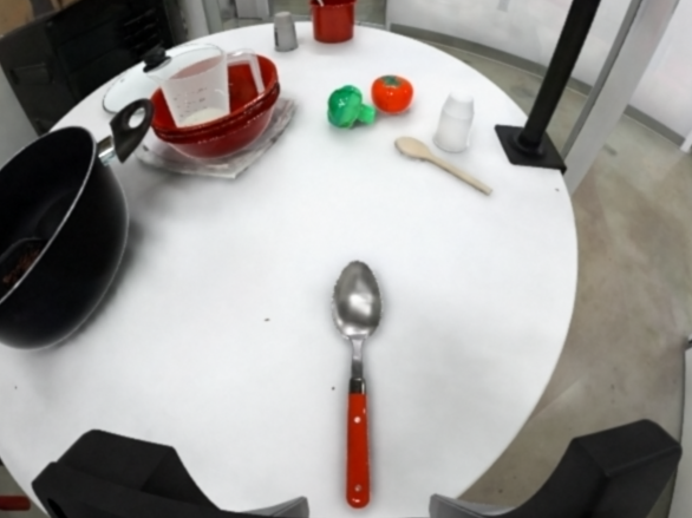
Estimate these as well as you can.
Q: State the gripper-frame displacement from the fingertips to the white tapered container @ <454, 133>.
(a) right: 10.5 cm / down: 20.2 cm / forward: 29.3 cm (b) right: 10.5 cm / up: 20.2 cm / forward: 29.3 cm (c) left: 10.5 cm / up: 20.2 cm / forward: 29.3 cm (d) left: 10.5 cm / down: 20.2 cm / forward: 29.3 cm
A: (b) right: 10.5 cm / up: 20.2 cm / forward: 29.3 cm
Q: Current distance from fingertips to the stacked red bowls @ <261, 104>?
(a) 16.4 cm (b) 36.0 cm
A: (b) 36.0 cm
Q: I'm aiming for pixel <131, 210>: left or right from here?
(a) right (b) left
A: (b) left
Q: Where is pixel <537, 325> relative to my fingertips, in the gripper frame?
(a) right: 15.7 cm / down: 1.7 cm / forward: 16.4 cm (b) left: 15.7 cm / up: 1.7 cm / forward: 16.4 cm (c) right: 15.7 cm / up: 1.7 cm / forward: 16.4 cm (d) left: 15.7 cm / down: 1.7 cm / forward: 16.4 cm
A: (c) right: 15.7 cm / up: 1.7 cm / forward: 16.4 cm
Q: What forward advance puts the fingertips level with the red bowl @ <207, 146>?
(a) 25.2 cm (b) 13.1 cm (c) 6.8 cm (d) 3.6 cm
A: (a) 25.2 cm
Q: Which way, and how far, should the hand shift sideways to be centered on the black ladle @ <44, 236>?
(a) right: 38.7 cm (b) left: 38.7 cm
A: (b) left: 38.7 cm
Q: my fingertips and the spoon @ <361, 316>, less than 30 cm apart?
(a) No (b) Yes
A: (b) Yes
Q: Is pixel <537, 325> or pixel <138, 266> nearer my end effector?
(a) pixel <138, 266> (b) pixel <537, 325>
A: (b) pixel <537, 325>
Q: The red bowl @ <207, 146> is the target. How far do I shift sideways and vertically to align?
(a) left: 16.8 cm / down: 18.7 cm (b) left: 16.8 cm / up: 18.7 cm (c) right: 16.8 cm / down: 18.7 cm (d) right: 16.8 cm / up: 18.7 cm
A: (b) left: 16.8 cm / up: 18.7 cm
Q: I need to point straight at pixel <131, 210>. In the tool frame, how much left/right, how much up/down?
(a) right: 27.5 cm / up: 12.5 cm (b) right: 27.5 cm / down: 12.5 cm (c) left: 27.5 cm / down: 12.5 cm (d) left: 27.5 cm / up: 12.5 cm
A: (d) left: 27.5 cm / up: 12.5 cm
